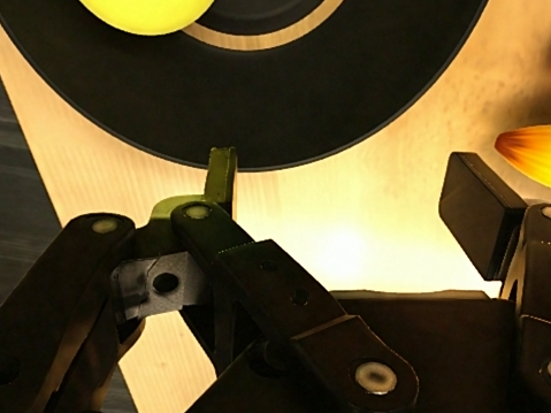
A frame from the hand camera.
what in-plane offset gets the end effector aligned with the spot at column 457, row 252 in the wrist cam view Right by 94mm / down by 98mm.
what in-plane offset gets the end effector aligned with the spot at column 21, row 29 in the wrist cam view Left by 103mm / up by 36mm.
Lateral offset, tool tip to the spot at column 274, row 174? Left by 13mm.
Ignoring left-right and up-down, how far ahead of the fingers along the approach axis is the spot at column 457, row 252? 98mm.
Along the approach vector, what's the offset from the TCP to the spot at column 21, row 29? 44mm.
How far in the gripper's pointing direction does the spot at column 274, row 174 lie beyond the fingertips? 102mm.
